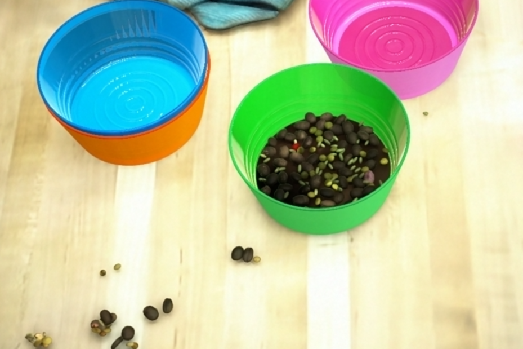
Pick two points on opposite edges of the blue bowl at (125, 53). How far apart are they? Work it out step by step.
True span ≈ 11.7 cm
Edge pixels: (37, 67), (206, 67)
Span in pixels = 206 - 37 = 169 px
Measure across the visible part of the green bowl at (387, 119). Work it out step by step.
True span ≈ 11.8 cm
Edge pixels: (274, 73), (374, 213)
Span in pixels = √((374 - 274)² + (213 - 73)²) = 172 px
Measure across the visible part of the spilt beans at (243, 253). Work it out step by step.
True span ≈ 1.5 cm
Edge pixels: (231, 252), (253, 255)
Span in pixels = √((253 - 231)² + (255 - 252)²) = 22 px
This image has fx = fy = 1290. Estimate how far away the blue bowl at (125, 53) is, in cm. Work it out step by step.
Depth = focal length · true span / span in pixels = 1290 · 11.7 / 169 = 89.3 cm
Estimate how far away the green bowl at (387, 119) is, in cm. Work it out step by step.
Depth = focal length · true span / span in pixels = 1290 · 11.8 / 172 = 88.5 cm
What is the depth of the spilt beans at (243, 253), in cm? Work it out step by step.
Depth = focal length · true span / span in pixels = 1290 · 1.5 / 22 = 88.0 cm
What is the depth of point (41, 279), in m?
0.86
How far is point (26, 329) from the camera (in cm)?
83.5
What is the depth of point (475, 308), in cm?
81.0
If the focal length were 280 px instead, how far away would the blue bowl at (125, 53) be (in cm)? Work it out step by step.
Depth = focal length · true span / span in pixels = 280 · 11.7 / 169 = 19.4 cm
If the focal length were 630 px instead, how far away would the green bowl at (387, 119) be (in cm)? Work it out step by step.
Depth = focal length · true span / span in pixels = 630 · 11.8 / 172 = 43.2 cm
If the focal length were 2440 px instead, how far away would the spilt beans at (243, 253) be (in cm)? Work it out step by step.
Depth = focal length · true span / span in pixels = 2440 · 1.5 / 22 = 166.4 cm
